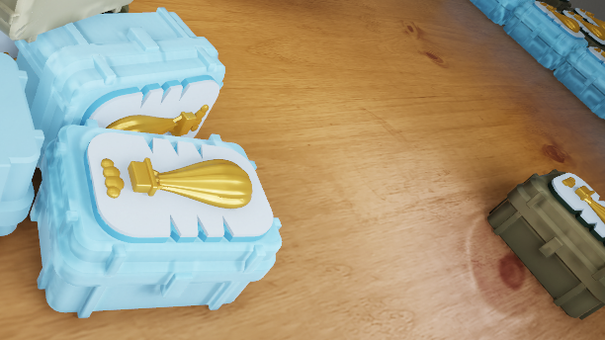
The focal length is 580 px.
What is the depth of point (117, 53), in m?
0.259
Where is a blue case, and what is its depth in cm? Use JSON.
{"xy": [123, 186], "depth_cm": 22.1}
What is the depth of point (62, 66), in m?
0.242
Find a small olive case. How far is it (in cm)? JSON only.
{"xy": [530, 217], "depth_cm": 41.1}
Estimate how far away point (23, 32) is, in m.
0.235
